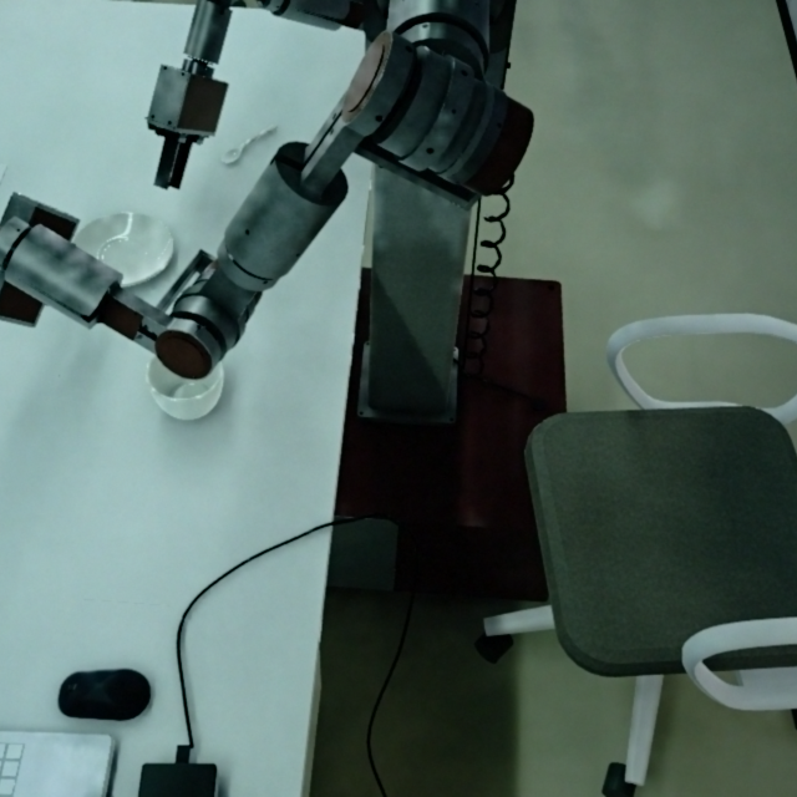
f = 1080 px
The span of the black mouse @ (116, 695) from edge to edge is 5 centimeters.
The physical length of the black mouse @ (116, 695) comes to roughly 10 centimeters.
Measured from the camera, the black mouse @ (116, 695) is 115 centimeters away.
